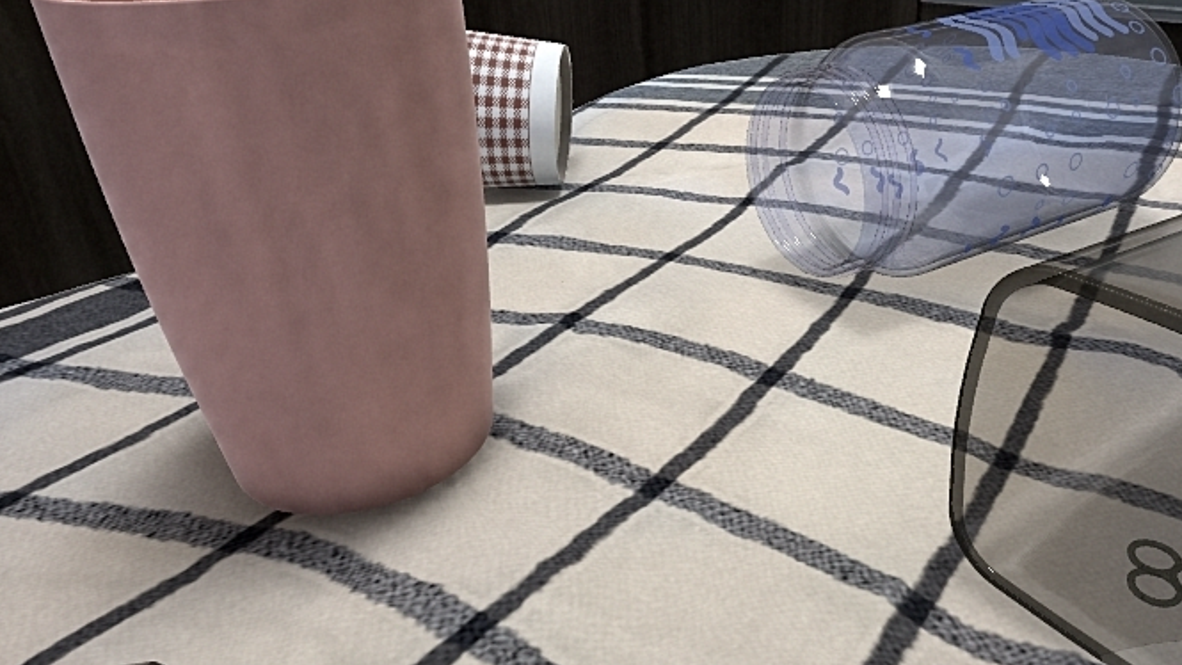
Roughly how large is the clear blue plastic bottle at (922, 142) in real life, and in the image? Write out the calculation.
Actual size: about 12.9 cm
Edges: (753, 199), (1178, 58)
Apparent size = sqrt((1178 - 753)^2 + (199 - 58)^2) = 448 px
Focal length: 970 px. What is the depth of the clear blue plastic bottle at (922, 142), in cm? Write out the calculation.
Distance from the camera = focal length * actual size / apparent size = 970 * 12.9 / 448 = 27.9 cm
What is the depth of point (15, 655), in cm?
17.2
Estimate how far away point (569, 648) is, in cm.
16.7
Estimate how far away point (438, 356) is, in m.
0.194
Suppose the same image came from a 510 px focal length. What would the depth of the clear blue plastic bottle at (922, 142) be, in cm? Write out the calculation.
Distance from the camera = focal length * actual size / apparent size = 510 * 12.9 / 448 = 14.7 cm
